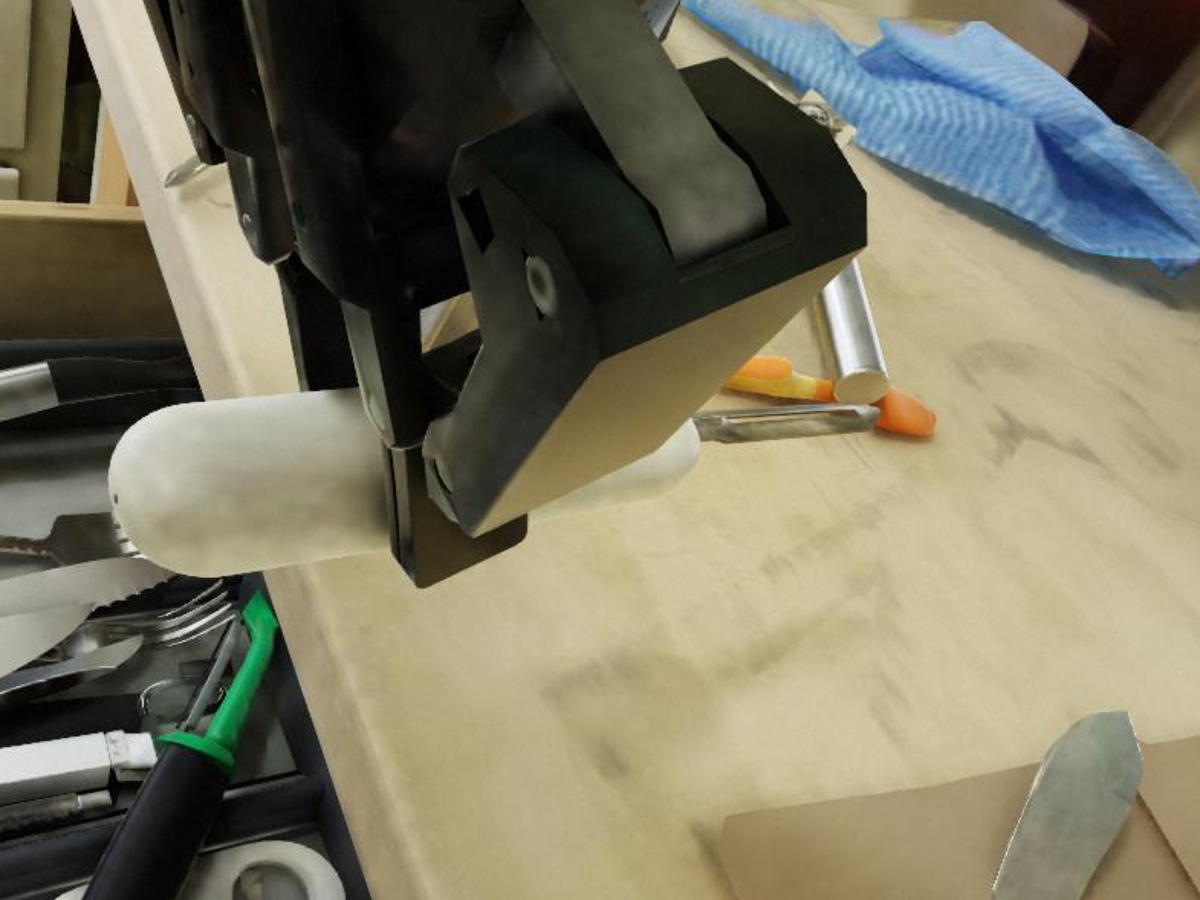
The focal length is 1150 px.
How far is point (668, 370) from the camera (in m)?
0.101
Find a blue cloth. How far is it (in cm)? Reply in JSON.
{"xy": [896, 95], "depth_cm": 57.5}
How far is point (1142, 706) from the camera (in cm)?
34.0
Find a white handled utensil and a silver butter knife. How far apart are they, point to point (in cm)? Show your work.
White handled utensil: pixel (205, 482), depth ≈ 16.6 cm
Silver butter knife: pixel (1070, 818), depth ≈ 27.6 cm
Offset in the image plane ≈ 19.8 cm
Depth offset = 27.6 − 16.6 = 11.0 cm
Straight-line distance = √(offset in the image plane² + depth offset²) = √(19.8² + 11.0²) = 22.7 cm
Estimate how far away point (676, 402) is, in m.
0.118
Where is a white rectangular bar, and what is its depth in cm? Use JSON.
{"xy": [118, 751], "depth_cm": 40.7}
